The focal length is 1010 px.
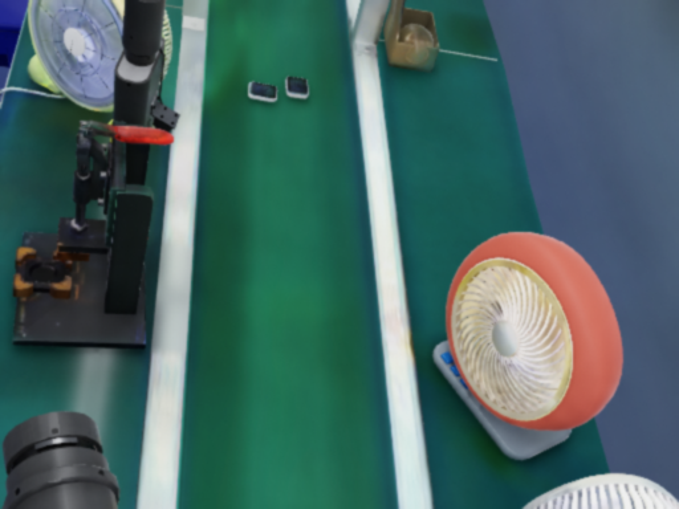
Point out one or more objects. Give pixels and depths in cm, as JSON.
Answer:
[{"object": "black press fixture", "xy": [80, 269], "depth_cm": 131.7}, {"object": "brown container", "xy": [418, 28], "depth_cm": 180.3}, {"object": "coral desk fan", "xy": [565, 338], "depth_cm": 115.6}]

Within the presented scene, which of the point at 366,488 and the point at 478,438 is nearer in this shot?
the point at 366,488

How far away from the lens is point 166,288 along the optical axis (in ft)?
4.419

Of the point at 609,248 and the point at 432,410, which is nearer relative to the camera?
the point at 432,410

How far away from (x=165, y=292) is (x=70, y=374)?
17.8 cm

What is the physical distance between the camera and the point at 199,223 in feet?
4.742

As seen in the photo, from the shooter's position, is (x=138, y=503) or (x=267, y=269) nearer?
(x=138, y=503)

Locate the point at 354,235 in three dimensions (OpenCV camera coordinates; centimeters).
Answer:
(2.3, -2.8, 150.2)

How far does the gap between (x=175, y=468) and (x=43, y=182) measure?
0.490 meters

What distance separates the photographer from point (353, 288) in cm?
142.9

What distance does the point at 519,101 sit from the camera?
3.144 m

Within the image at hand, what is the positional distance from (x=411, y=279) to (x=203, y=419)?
396mm

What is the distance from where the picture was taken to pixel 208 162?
1536mm

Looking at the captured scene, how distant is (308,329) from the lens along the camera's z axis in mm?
1359

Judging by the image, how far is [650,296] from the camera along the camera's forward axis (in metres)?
2.675

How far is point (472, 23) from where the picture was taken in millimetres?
1978

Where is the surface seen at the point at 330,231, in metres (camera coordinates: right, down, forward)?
(-0.013, -0.034, 1.496)

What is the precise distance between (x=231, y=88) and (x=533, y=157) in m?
1.498
